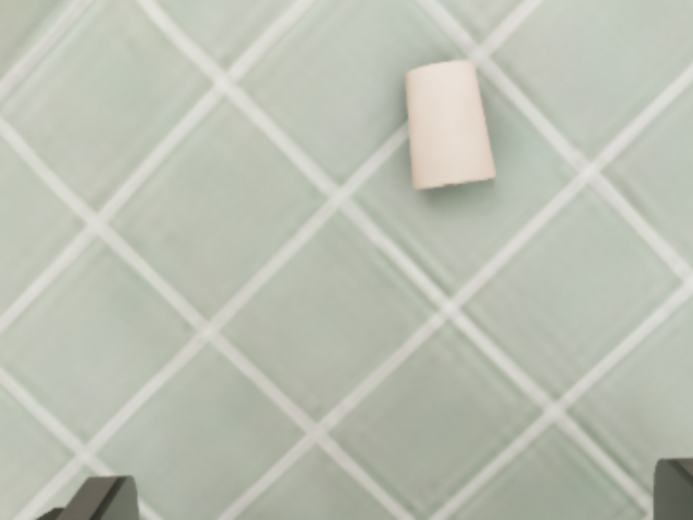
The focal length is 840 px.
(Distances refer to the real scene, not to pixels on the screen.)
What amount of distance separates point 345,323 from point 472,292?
0.108 feet

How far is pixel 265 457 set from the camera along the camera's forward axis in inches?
8.60

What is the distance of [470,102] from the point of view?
7.52 inches

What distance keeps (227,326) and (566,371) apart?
0.287 ft

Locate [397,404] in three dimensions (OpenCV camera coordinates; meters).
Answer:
(0.013, 0.037, 0.216)

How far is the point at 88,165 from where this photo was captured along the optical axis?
20.9cm

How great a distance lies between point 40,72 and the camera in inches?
8.14

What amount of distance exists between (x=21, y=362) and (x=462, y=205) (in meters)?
0.12

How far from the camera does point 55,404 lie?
0.22m

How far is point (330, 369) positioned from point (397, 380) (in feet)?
0.06

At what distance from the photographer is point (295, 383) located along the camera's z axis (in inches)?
8.49

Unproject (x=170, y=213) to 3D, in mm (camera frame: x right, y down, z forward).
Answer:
(-44, -12, 211)

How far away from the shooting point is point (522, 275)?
21.2 centimetres

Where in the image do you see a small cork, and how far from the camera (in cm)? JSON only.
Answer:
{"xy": [462, 138], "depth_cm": 18.9}

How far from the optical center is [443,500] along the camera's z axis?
219mm
